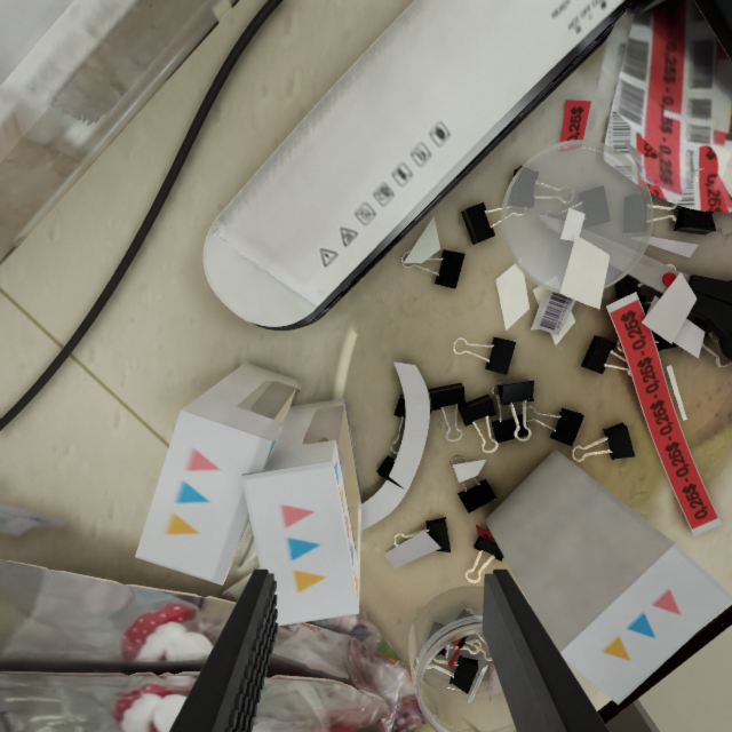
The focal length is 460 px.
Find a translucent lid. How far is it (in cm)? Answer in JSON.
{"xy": [614, 214], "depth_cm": 32.1}
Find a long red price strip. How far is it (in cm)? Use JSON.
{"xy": [689, 499], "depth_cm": 36.4}
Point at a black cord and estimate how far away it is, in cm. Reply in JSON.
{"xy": [32, 390], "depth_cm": 34.4}
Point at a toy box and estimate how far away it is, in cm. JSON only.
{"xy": [324, 543], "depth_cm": 22.2}
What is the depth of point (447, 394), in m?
0.344
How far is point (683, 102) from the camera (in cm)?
32.1
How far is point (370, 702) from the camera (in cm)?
34.9
